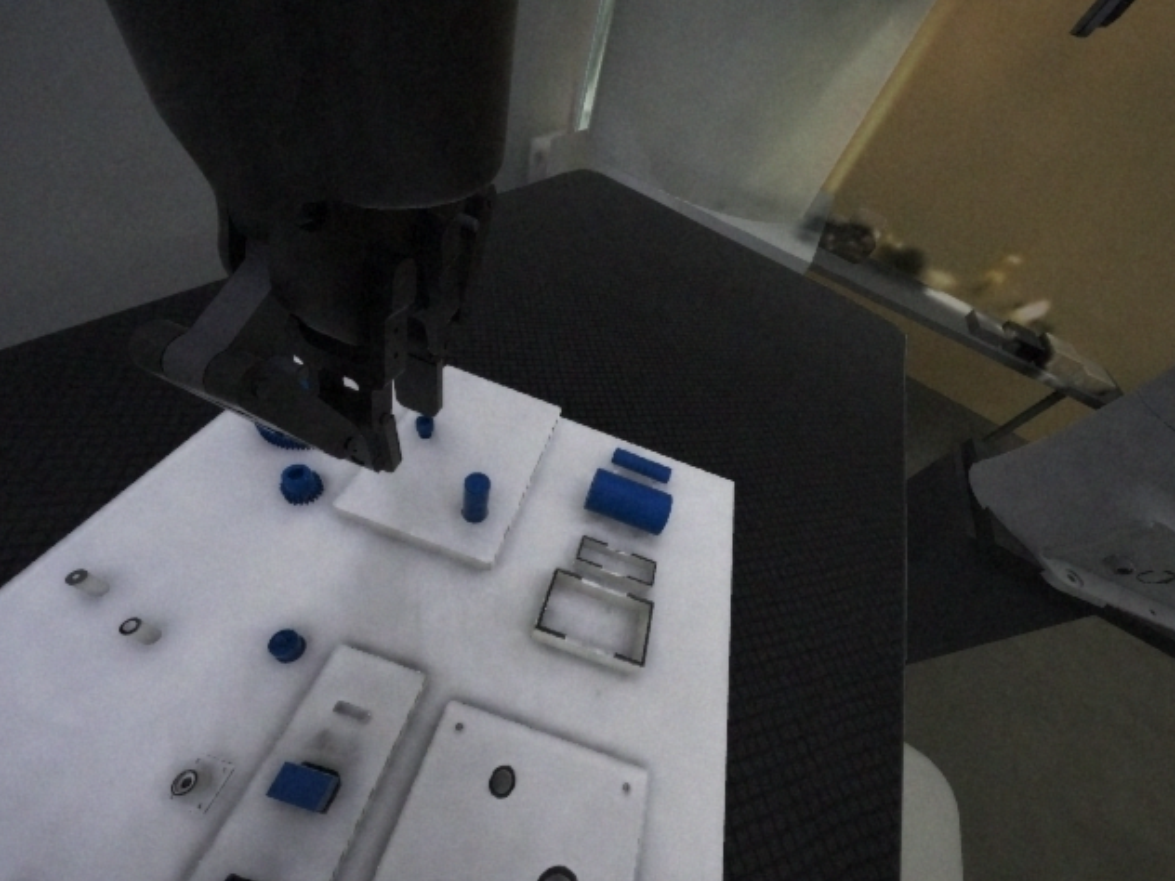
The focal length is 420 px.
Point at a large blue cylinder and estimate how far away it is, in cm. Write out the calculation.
Pixel: (608, 499)
Edge pixels: (589, 487), (668, 517)
Apparent size = √((668 − 589)² + (517 − 487)²) = 85 px
Physical size ≈ 6.0 cm
Distance = focal length × physical size ÷ apparent size = 420 × 6.0 ÷ 85 = 29.6 cm
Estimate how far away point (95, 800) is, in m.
0.173
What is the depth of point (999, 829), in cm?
95.2
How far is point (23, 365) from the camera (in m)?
0.287
